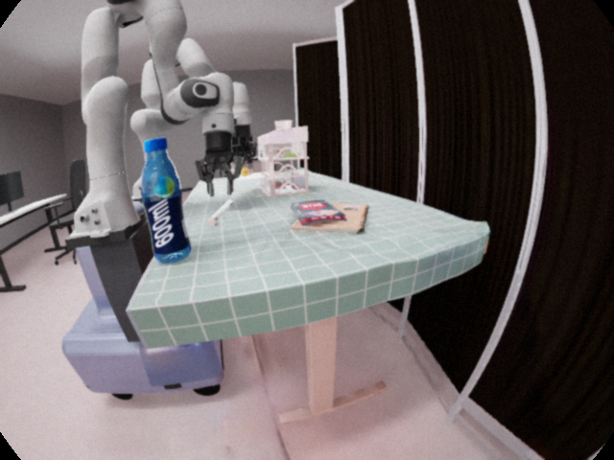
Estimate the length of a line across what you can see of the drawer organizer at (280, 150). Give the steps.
Physical span ≈ 22.3 cm
Edge pixels: (269, 132), (272, 196)
Span in the image = sqrt((272 - 269)^2 + (196 - 132)^2) = 64 px
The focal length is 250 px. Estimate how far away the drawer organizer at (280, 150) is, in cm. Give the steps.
Distance from the camera = focal length * physical span / span in the image = 250 * 22.3 / 64 = 87.1 cm
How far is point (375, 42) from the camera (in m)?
0.90
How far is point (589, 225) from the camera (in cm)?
26.3
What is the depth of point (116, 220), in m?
0.51
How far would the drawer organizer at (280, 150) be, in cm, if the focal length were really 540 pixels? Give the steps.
Distance from the camera = focal length * physical span / span in the image = 540 * 22.3 / 64 = 188.2 cm
